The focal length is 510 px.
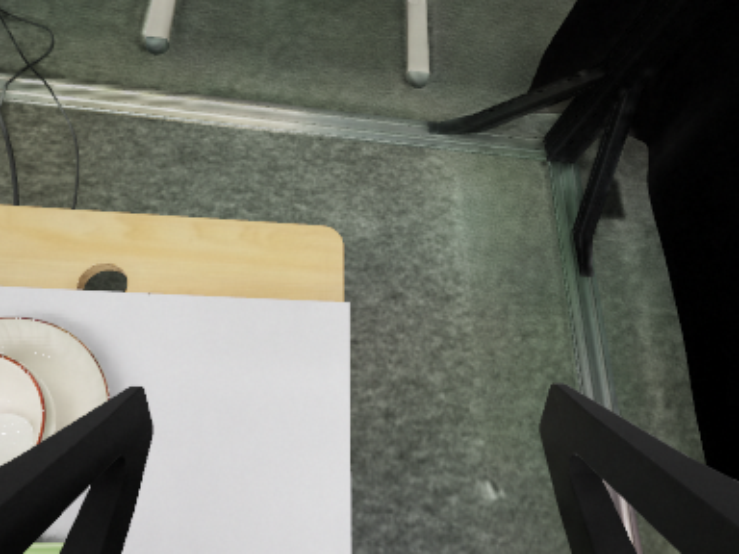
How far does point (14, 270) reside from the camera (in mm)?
494

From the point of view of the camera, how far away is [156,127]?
1270 mm

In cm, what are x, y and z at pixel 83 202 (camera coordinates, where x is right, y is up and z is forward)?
(-66.9, 17.4, 115.6)

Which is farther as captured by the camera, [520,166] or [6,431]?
[520,166]

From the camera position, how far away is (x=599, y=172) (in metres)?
1.258

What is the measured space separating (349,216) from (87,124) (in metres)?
0.695

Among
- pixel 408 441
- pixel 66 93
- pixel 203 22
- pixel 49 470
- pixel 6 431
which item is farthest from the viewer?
pixel 203 22

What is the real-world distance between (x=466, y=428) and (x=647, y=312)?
1.908 ft

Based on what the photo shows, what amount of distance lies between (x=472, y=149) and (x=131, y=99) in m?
0.902

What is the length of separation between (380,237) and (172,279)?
0.787 metres

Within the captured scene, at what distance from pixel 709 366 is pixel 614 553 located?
119.5 cm

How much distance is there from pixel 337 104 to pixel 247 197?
387 mm

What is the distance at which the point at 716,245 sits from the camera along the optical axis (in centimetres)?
108.5

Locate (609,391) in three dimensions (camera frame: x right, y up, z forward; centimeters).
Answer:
(54.7, -26.2, 119.6)

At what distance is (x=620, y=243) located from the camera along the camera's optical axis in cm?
139.5

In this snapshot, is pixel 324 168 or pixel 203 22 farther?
pixel 203 22

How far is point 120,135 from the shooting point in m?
1.242

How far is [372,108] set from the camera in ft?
4.663

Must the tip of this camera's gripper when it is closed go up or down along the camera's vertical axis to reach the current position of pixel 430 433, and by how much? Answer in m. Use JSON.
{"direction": "down", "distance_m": 0.308}

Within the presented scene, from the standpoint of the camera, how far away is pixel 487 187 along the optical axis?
4.551 feet

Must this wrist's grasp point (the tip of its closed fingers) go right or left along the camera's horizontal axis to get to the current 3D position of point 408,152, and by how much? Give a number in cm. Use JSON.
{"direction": "right", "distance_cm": 11.1}

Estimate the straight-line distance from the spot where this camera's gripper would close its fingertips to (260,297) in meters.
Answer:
0.432

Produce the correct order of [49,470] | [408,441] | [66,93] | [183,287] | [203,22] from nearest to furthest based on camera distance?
1. [49,470]
2. [183,287]
3. [408,441]
4. [66,93]
5. [203,22]

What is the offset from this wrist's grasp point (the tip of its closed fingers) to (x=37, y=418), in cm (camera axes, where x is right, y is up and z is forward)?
(-27.0, -8.8, 29.4)

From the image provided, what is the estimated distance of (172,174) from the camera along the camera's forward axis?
4.028 feet

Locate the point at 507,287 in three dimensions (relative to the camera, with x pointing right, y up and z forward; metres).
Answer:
(0.339, -0.026, 1.278)

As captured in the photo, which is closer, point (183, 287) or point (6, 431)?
point (6, 431)
